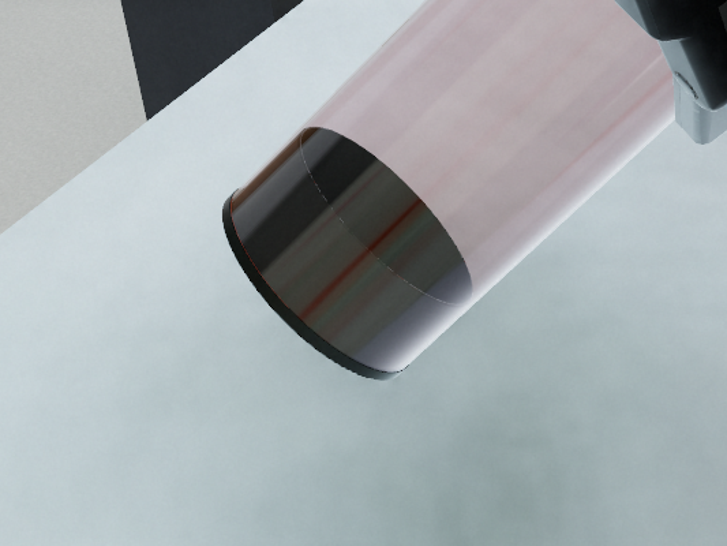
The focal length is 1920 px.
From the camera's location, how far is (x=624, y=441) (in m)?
0.366

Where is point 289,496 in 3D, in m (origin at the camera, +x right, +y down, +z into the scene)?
(-0.014, 0.042, 0.364)

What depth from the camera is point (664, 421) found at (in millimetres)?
369

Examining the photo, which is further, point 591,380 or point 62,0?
point 62,0

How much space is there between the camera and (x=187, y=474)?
1.219 feet

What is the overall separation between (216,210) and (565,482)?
4.50 inches

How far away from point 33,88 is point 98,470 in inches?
56.04

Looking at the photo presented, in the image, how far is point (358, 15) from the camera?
0.485m

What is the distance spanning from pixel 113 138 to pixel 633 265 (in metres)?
1.320

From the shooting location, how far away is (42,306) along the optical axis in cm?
41.3

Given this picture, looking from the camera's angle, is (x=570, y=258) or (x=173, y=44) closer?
(x=570, y=258)

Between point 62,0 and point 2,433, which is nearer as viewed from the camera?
point 2,433

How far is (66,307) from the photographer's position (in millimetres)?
412

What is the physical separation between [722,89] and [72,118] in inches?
58.09

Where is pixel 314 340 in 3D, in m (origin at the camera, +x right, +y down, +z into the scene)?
(-0.009, 0.012, 0.334)

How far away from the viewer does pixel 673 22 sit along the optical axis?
0.861 feet

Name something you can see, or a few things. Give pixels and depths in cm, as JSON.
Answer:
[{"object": "clear ball sleeve", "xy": [557, 79], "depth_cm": 31.2}]

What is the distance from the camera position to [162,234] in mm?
428
